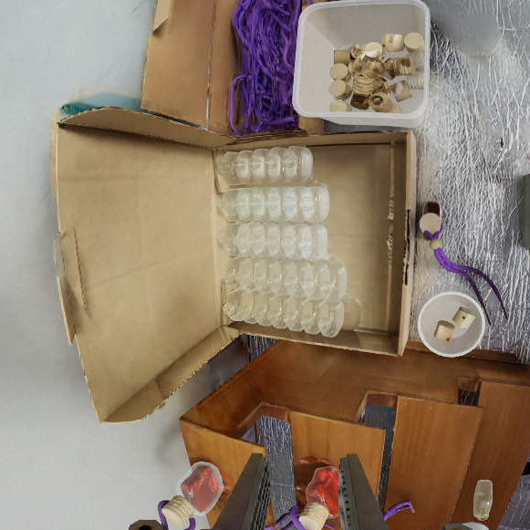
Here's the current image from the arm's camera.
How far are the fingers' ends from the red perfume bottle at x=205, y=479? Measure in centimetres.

12.9 cm.

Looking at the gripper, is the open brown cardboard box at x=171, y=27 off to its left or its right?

Left.

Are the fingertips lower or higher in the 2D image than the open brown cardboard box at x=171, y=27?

Lower.

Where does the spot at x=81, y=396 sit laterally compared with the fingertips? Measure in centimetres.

Left by 18.0 cm.

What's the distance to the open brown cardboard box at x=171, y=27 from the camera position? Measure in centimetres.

22.7 cm.

